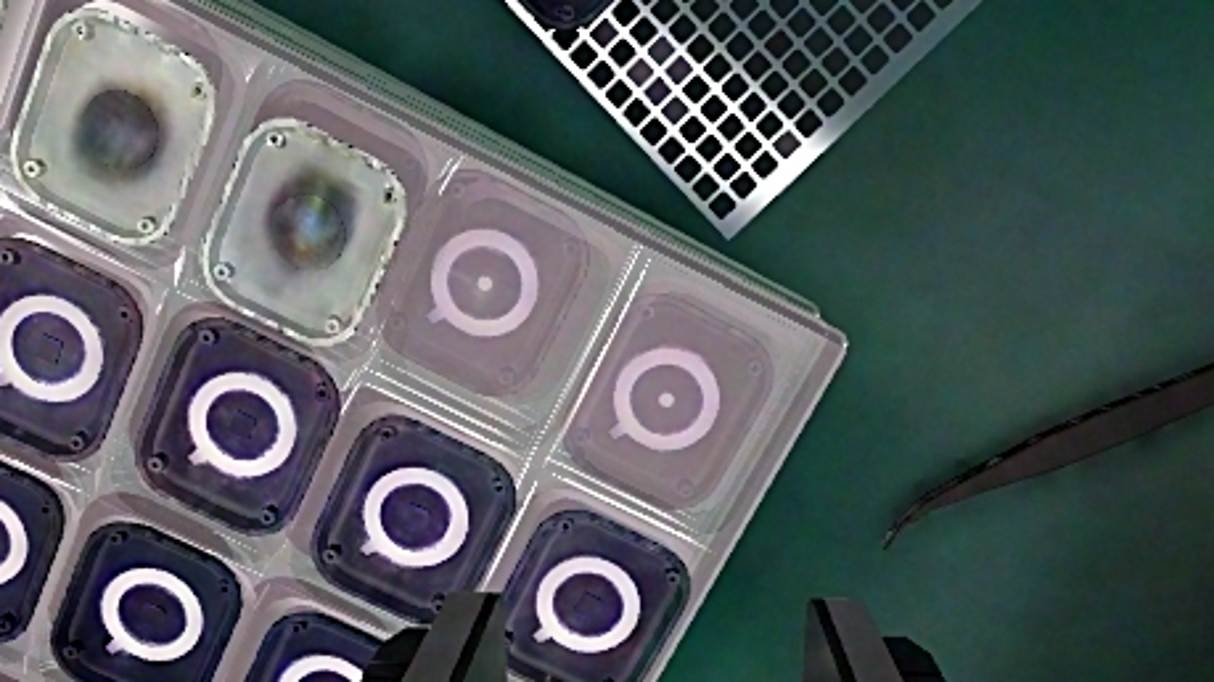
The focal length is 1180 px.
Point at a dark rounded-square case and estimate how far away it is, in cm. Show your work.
Location: (445, 527)
Edges: (373, 605), (452, 439)
Apparent size = √((452 − 373)² + (605 − 439)²) = 184 px
Real size ≈ 4.2 cm
Distance from the camera = focal length × real size ÷ apparent size = 1180 × 4.2 ÷ 184 = 26.9 cm
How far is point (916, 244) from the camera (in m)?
0.283
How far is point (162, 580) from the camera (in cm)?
26.9
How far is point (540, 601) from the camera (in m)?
0.267
